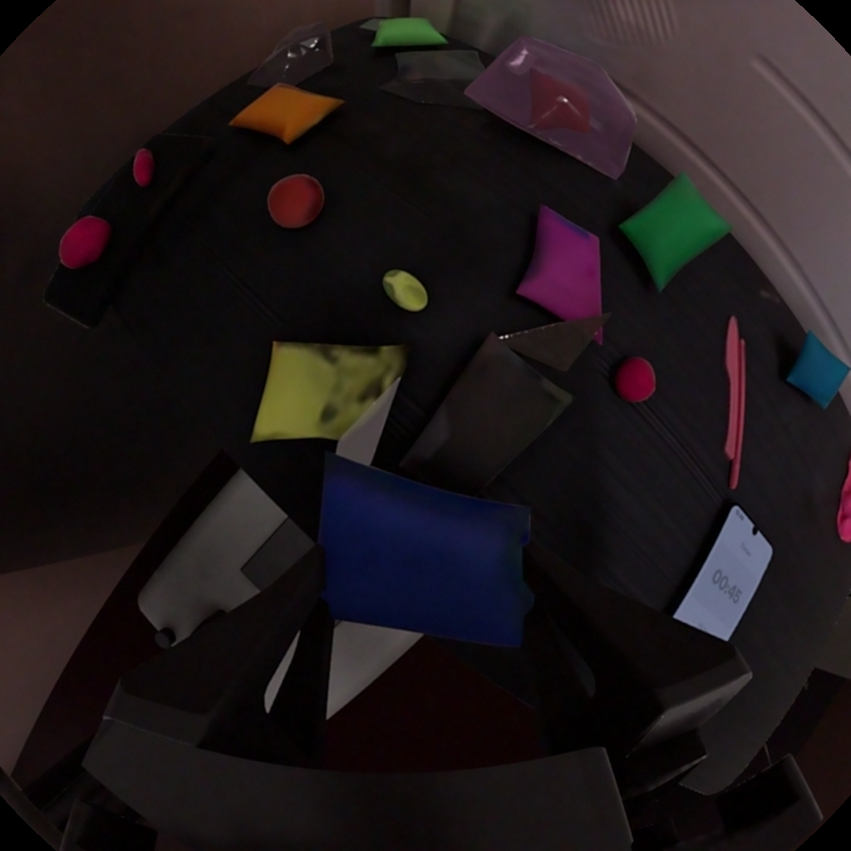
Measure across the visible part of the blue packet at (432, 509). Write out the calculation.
Physical size ≈ 5.7 cm
Edges: (321, 500), (530, 518)
Size in the image = sqrt((530 - 321)^2 + (518 - 500)^2) = 210 px
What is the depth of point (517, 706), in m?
0.812
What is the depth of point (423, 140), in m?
0.216
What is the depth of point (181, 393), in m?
0.185
